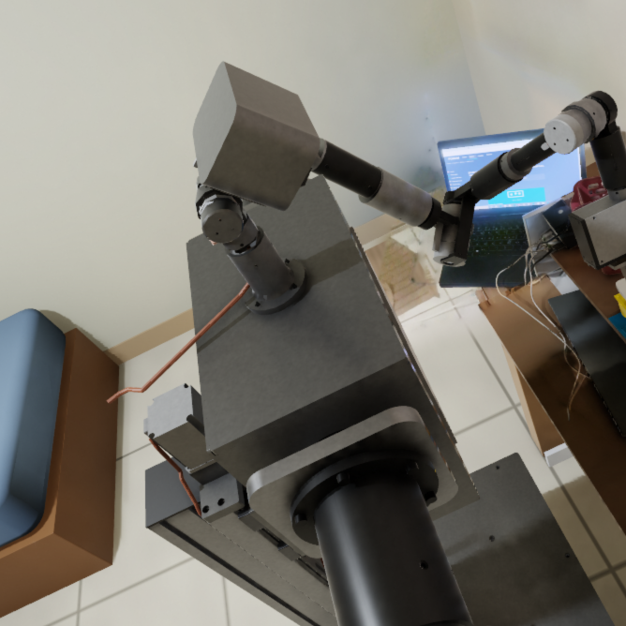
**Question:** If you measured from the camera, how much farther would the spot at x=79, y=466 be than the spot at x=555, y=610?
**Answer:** About 1.03 m

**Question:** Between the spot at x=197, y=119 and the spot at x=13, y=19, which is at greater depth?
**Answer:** The spot at x=13, y=19

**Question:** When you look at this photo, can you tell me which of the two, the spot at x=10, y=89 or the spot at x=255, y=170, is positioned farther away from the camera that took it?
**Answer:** The spot at x=10, y=89

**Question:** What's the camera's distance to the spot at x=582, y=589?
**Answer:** About 1.21 m

